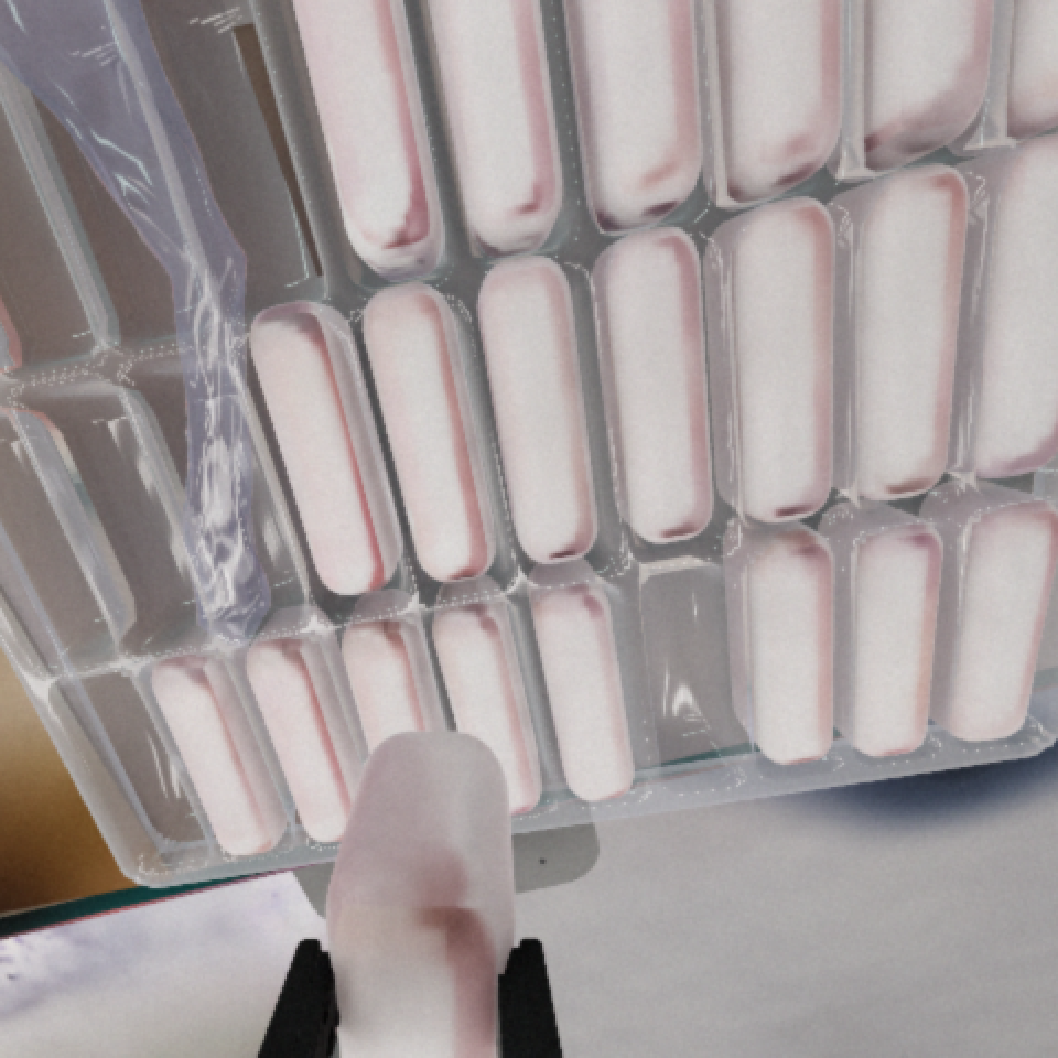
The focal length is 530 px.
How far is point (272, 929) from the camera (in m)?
1.449
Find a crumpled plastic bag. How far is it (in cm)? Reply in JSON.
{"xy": [91, 98], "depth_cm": 15.3}
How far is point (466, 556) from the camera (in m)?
0.196
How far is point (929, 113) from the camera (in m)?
0.153
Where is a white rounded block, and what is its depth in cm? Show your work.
Location: (430, 962)
Edge pixels: (326, 894), (515, 894)
Size in the image = 515 - 326 = 189 px
Physical size ≈ 2.9 cm
Distance = focal length * physical size / size in the image = 530 * 2.9 / 189 = 8.1 cm
